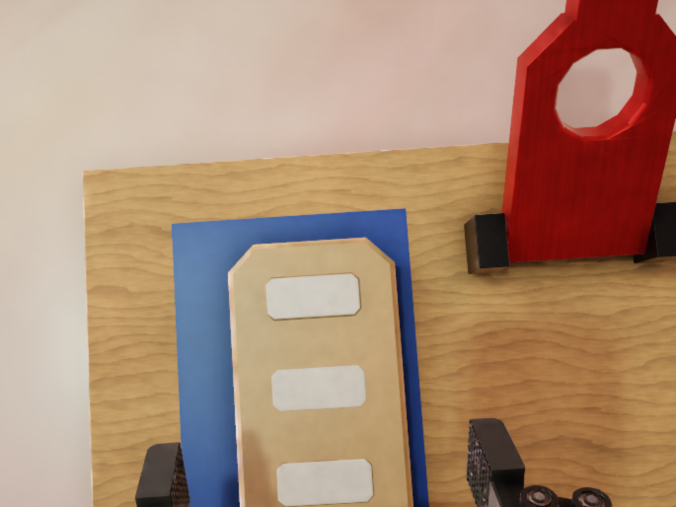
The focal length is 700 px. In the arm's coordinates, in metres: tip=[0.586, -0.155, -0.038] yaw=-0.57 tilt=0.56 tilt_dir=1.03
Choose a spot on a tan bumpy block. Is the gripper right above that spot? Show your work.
Tan bumpy block: pixel (316, 439)
Where the gripper would land: (324, 437)
Offset right in the picture ≈ -0.002 m
Offset up in the picture ≈ 0.000 m
Picture right, in the arm's axes = (cos(yaw), sin(yaw)) = (cos(-0.57), sin(-0.57)) = (0.842, -0.540)
Picture up, in the arm's axes = (-sin(yaw), cos(yaw)) = (0.540, 0.842)
Move = offset right * picture right + offset up * picture up = -0.002 * (0.842, -0.540) + 0.000 * (0.540, 0.842) = (-0.002, 0.001) m
Goal = tip + move = (0.586, -0.155) + (-0.002, 0.001) = (0.584, -0.154) m
Distance to move = sqrt((-0.002)^2 + 0.001^2) = 0.002 m
Lined up (within 0.02 m)? 0.002 < 0.02, so yes
